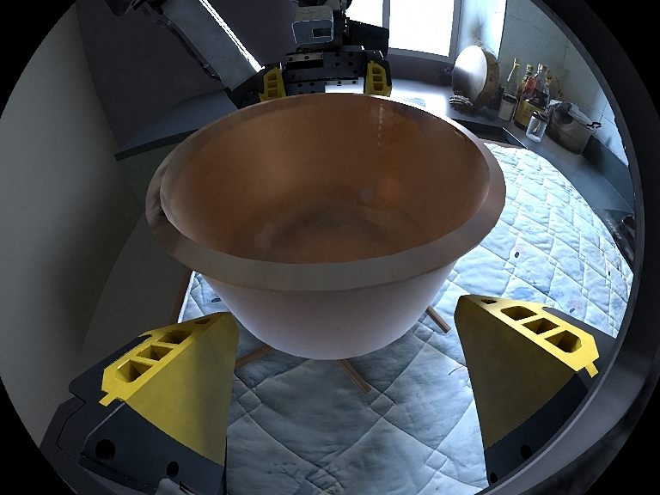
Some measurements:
Between the brown pot near (377, 180) and the wooden chopstick near (360, 382), the more distant from the lens is the brown pot.
The distance of the clear jar near (534, 132) from the wooden chopstick near (360, 382) is about 39.5in.
The distance from the camera to the spot at pixel (304, 205) is 11.5in.
The distance from the camera to the pressure cooker near (572, 132) comes out to 22.0in.
Of the clear jar near (534, 132) and the spot at pixel (344, 191), the more remote from the camera is the clear jar near (534, 132).
